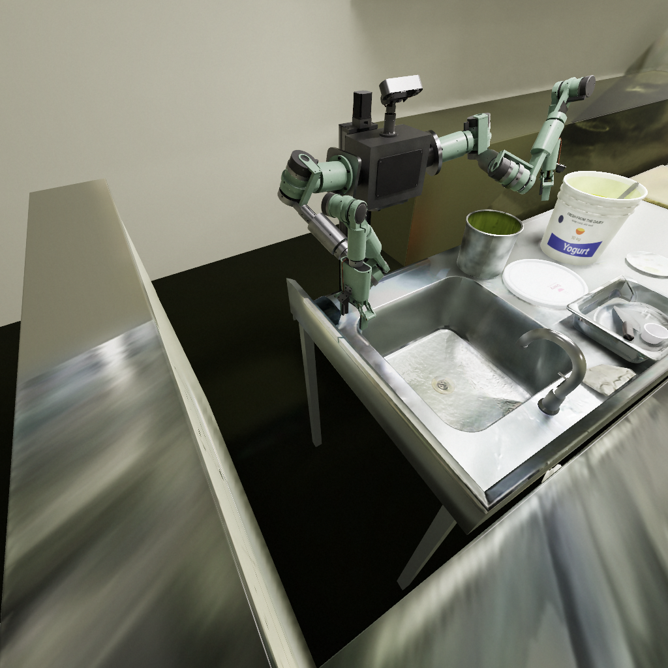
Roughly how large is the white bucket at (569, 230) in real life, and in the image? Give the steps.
Actual size ≈ 35.2 cm
Edges: (577, 265), (609, 173)
Size in pixels = sqrt((609 - 577)^2 + (265 - 173)^2) = 97 px
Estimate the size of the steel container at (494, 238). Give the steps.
Actual size ≈ 25.4 cm
Edges: (483, 278), (497, 210)
Size in pixels = sqrt((497 - 483)^2 + (278 - 210)^2) = 69 px
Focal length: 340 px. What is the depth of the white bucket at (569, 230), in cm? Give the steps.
Distance from the camera = focal length * actual size / size in pixels = 340 * 35.2 / 97 = 123.4 cm
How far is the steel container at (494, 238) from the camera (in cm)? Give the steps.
Distance from the camera = focal length * actual size / size in pixels = 340 * 25.4 / 69 = 125.2 cm
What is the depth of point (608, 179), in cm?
128.7
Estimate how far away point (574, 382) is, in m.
0.774
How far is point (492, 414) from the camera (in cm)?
116.8
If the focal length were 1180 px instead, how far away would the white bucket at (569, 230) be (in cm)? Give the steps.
Distance from the camera = focal length * actual size / size in pixels = 1180 * 35.2 / 97 = 428.2 cm
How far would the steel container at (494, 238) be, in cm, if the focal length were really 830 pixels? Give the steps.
Distance from the camera = focal length * actual size / size in pixels = 830 * 25.4 / 69 = 305.5 cm
